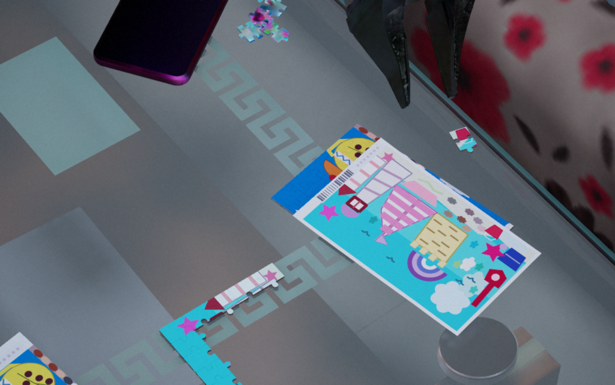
Input: What's the camera depth reading for the seaside scene picture card at <363, 218>?
[1] 0.33 m
[2] 1.59 m
[3] 0.72 m
Output: 2
Input: Which is farther away in this picture, the spot at <496, 252> or the spot at <533, 168>?
[1] the spot at <533, 168>
[2] the spot at <496, 252>
Output: 1
Input: Where along the depth axis is the blue picture card at <362, 137>, counting from the camera?
[1] 1.65 m
[2] 3.40 m
[3] 7.02 m
Output: 1
Input: In this picture, how far from the camera is the spot at <506, 70>?
[1] 1.82 m
[2] 0.84 m
Output: 1
Input: Determine whether the spot at <138, 2> is located at a distance greater than 0.81 m from the camera.
[1] No
[2] Yes
Output: 2
